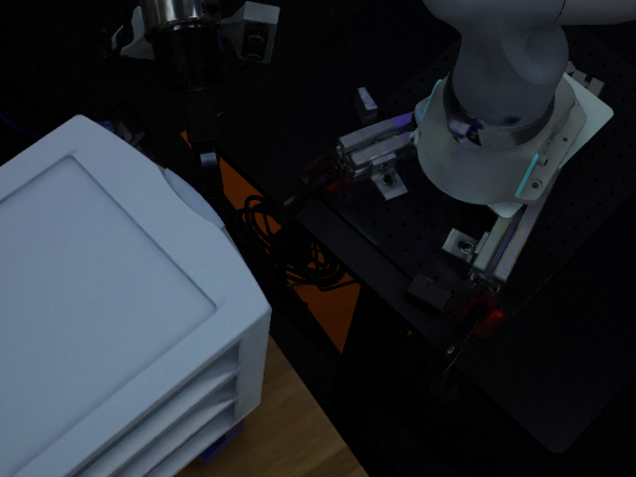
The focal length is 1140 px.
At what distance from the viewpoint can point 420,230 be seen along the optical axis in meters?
1.387

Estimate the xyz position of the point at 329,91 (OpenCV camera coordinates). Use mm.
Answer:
(15, -192, 1481)

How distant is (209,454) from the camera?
1.220 m

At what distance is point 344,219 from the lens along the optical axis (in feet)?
4.551

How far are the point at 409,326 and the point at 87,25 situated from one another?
1.310m

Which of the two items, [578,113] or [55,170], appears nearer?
[55,170]

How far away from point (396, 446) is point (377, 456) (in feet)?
0.224

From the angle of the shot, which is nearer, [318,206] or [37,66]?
[318,206]

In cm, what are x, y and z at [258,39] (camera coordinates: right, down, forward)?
(-6.3, -21.4, 121.9)

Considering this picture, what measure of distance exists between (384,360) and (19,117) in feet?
3.279

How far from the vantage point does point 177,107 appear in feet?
7.555

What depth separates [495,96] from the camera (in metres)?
1.175

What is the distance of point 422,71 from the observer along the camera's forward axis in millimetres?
1497

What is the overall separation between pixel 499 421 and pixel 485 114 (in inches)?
38.38

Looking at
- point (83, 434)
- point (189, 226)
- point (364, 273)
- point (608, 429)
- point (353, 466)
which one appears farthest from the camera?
point (608, 429)

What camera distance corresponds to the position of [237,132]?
4.721ft

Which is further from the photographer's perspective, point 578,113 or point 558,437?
point 578,113

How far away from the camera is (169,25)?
3.988ft

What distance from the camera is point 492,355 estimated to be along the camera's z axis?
133.0 centimetres

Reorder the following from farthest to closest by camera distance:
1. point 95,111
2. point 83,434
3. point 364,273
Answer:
point 95,111 > point 364,273 > point 83,434

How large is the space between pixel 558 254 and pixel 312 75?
394 mm

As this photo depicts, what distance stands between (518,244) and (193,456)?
17.90 inches

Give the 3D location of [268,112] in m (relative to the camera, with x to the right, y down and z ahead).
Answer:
(-0.063, -0.162, 1.457)
